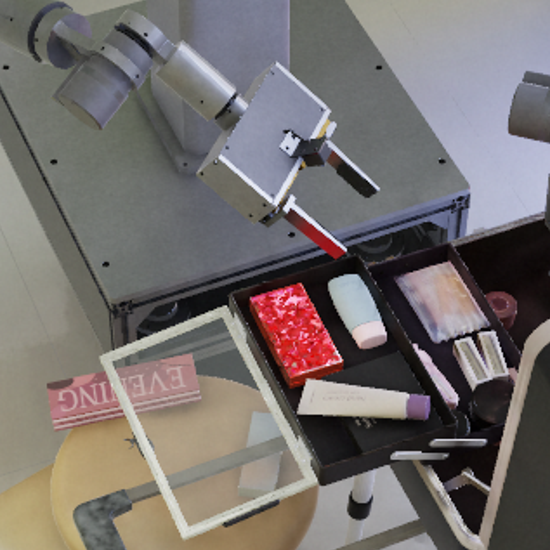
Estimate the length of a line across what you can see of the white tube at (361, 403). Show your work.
True size ≈ 11.4 cm
Opposite edges: (302, 396), (405, 409)
Apparent size = √((405 − 302)² + (409 − 396)²) = 104 px
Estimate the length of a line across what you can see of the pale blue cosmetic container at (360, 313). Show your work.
True size ≈ 4.1 cm
Opposite edges: (336, 310), (369, 293)
Apparent size = √((369 − 336)² + (310 − 293)²) = 37 px
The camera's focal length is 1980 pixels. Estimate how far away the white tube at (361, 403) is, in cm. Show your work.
Distance from the camera = focal length × true size ÷ apparent size = 1980 × 11.4 ÷ 104 = 217.0 cm
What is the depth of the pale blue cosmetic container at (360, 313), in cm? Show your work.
Distance from the camera = focal length × true size ÷ apparent size = 1980 × 4.1 ÷ 37 = 219.4 cm
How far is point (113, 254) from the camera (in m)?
2.560
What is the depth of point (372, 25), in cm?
346.6
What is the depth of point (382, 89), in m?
2.758
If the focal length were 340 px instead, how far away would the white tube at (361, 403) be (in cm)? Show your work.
Distance from the camera = focal length × true size ÷ apparent size = 340 × 11.4 ÷ 104 = 37.3 cm
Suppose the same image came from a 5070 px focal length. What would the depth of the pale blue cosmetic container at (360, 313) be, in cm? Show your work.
Distance from the camera = focal length × true size ÷ apparent size = 5070 × 4.1 ÷ 37 = 561.8 cm
